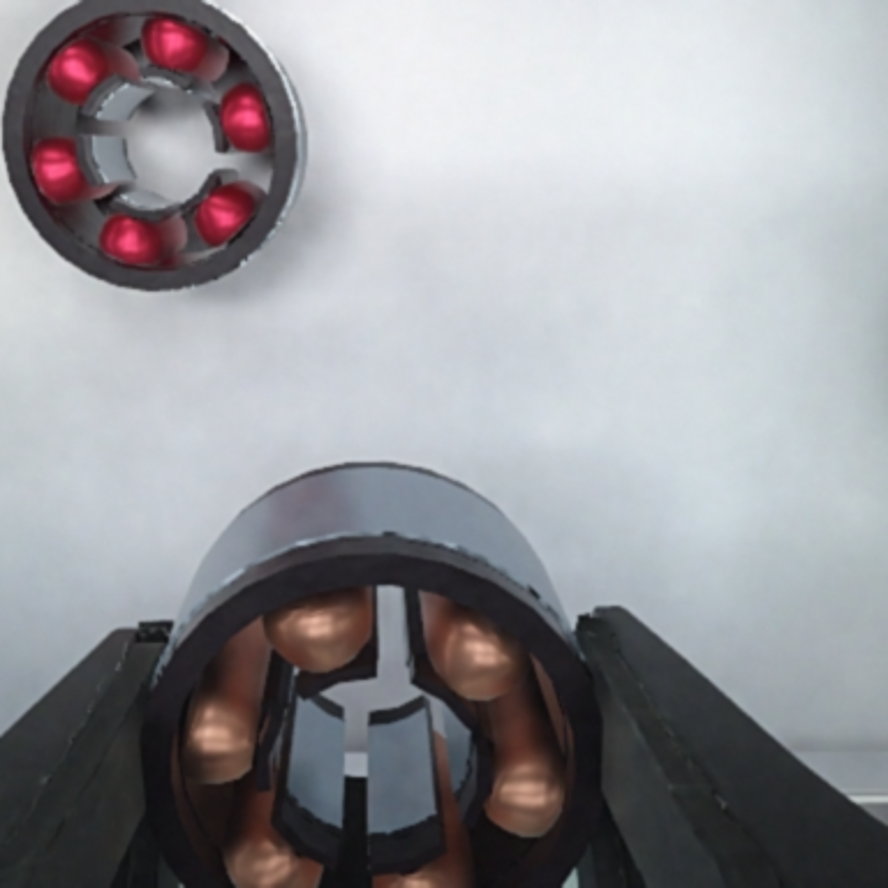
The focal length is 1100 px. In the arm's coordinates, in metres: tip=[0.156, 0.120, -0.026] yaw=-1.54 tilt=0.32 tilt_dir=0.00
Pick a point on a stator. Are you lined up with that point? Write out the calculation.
Stator: pixel (86, 38)
Spot straight below the gripper: (369, 457)
Gap right in the picture ≈ -0.031 m
Gap up in the picture ≈ 0.058 m
Picture right, in the arm's axes = (cos(yaw), sin(yaw)) = (cos(-1.54), sin(-1.54)) = (0.031, -1.000)
Picture up, in the arm's axes = (-sin(yaw), cos(yaw)) = (1.000, 0.031)
Move = gap right × picture right + gap up × picture up = -0.031 × (0.031, -1.000) + 0.058 × (1.000, 0.031) = (0.057, 0.033) m
New position = tip + move = (0.156, 0.120) + (0.057, 0.033) = (0.213, 0.153) m
Distance to move = √(0.057² + 0.033²) = 0.066 m
Lined up (within 0.02 m)? 0.066 ≥ 0.02, so no
